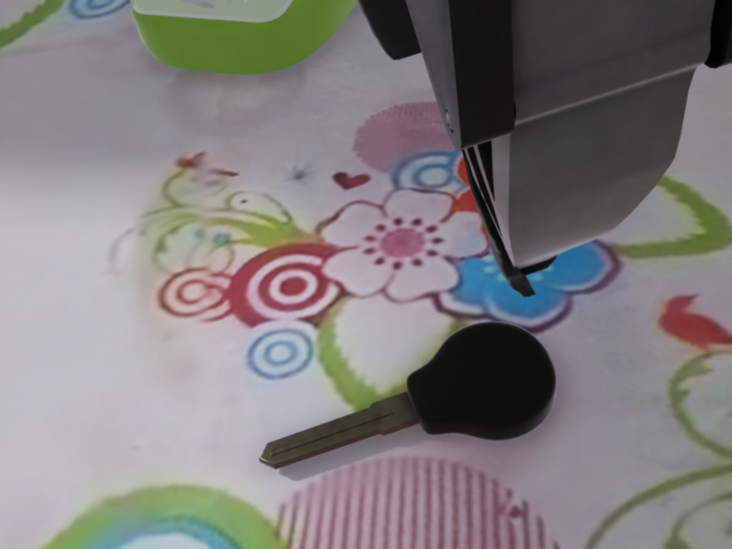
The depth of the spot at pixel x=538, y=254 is 136 millimeters.
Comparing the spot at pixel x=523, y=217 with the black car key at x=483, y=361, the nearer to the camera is the spot at pixel x=523, y=217.
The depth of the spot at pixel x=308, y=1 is 285 millimeters.
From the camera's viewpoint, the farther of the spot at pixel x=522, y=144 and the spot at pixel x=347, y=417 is the spot at pixel x=347, y=417.
